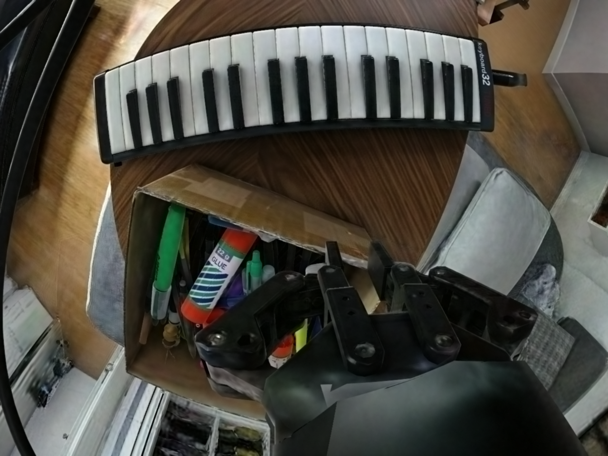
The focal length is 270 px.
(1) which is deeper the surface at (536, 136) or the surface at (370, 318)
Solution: the surface at (536, 136)
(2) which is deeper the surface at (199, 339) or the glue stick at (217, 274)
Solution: the glue stick at (217, 274)
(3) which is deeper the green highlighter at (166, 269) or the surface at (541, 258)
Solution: the surface at (541, 258)
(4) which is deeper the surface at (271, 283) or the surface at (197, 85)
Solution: the surface at (197, 85)
